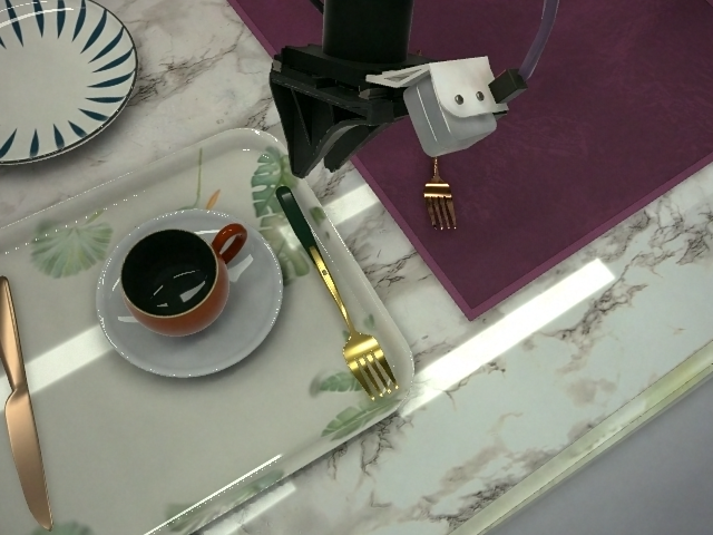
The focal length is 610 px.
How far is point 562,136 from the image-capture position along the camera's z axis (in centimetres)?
62.4

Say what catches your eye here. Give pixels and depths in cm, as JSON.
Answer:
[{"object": "copper fork", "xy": [429, 191], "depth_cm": 58.8}, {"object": "orange-red cup", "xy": [165, 292], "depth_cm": 51.9}, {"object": "gold fork", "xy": [290, 205], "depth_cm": 56.7}]

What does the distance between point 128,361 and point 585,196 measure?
44.9 cm

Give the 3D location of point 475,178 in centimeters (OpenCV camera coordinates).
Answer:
(11.6, -8.7, 59.9)

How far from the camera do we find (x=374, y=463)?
0.494 metres

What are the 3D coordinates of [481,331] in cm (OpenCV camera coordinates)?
(11.1, 5.7, 54.2)

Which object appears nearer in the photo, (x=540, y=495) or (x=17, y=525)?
(x=17, y=525)

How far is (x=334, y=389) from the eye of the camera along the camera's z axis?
51.0 cm

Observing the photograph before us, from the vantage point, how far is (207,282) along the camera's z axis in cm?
52.3

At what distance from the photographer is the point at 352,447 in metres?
0.498

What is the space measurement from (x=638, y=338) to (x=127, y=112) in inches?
20.96

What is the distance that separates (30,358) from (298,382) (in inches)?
8.74

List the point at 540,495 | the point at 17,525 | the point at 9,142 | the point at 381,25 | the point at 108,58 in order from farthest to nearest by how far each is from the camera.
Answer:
the point at 108,58 → the point at 9,142 → the point at 540,495 → the point at 17,525 → the point at 381,25

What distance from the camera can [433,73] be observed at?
1.073ft

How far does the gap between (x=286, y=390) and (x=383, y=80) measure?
271 mm

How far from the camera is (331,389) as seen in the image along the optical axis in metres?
0.510

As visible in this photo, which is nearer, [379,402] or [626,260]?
[379,402]

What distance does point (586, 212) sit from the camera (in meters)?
0.592
